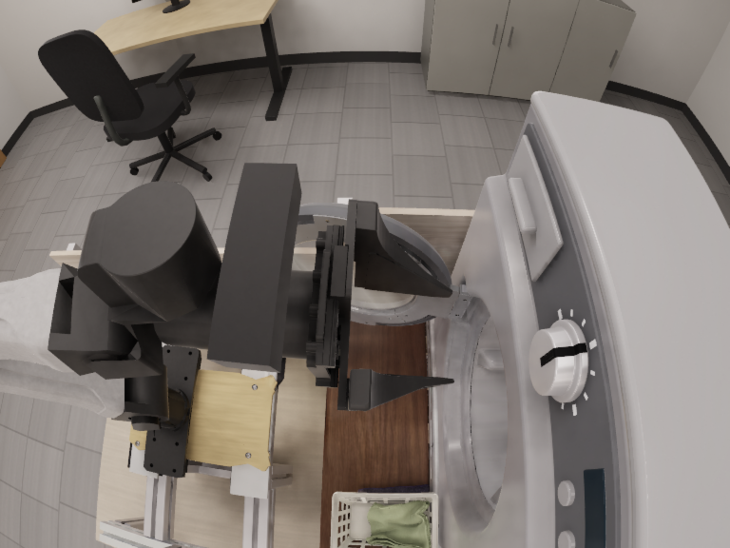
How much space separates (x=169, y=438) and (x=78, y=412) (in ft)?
4.699

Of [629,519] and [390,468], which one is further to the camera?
[390,468]

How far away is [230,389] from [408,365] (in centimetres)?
28.6

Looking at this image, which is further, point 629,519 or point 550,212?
point 550,212

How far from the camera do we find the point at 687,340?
138mm

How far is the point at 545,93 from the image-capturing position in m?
0.230

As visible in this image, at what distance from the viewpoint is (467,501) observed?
38.1cm

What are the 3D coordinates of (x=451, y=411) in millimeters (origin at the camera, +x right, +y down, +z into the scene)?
(119, 191, 488)

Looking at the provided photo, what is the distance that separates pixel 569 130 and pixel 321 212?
0.229 m

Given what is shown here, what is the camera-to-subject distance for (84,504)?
1111 mm

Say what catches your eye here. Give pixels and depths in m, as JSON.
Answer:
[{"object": "white basket", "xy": [361, 520], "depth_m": 0.477}, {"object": "washing machine soap drawer", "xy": [529, 204], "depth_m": 0.240}, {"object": "green cloth", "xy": [393, 533], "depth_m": 0.452}, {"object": "washing machine dial", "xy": [559, 348], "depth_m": 0.174}]

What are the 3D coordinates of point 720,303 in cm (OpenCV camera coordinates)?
(20.3, 1.7, 14.6)

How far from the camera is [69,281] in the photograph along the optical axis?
0.207 meters

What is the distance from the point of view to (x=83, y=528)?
105.4 cm

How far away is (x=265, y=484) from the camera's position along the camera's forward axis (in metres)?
0.446

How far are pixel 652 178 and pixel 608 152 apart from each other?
0.035m

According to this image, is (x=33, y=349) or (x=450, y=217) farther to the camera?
(x=450, y=217)

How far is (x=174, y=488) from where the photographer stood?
49.4cm
